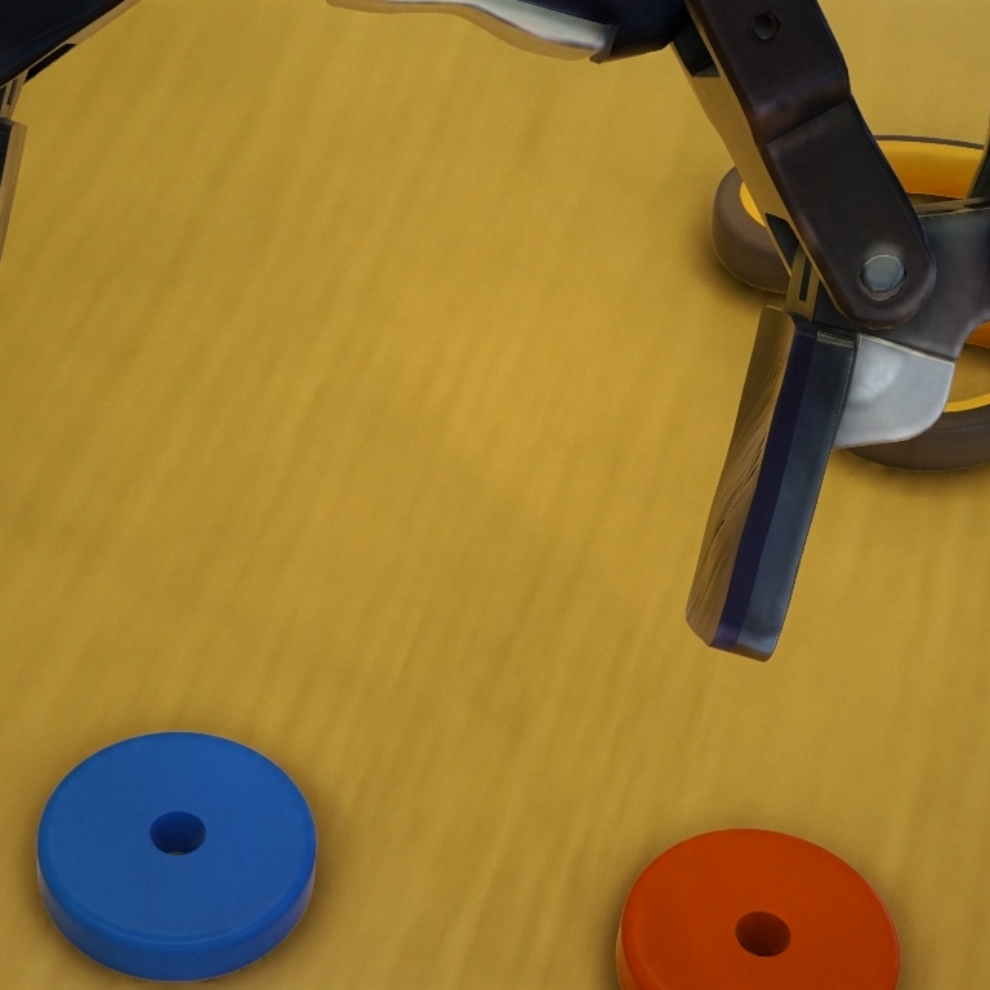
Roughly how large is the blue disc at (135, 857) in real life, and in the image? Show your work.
Actual size ~ 3.8 cm
Edges: (36, 857), (315, 857)
Size in the image = 315 - 36 = 279 px
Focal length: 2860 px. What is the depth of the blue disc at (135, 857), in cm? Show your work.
Depth = focal length * actual size / size in the image = 2860 * 3.8 / 279 = 39.0 cm
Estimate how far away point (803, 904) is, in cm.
38.9
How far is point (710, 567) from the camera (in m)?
0.324
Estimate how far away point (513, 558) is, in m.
0.444
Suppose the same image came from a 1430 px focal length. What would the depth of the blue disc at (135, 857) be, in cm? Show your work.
Depth = focal length * actual size / size in the image = 1430 * 3.8 / 279 = 19.5 cm
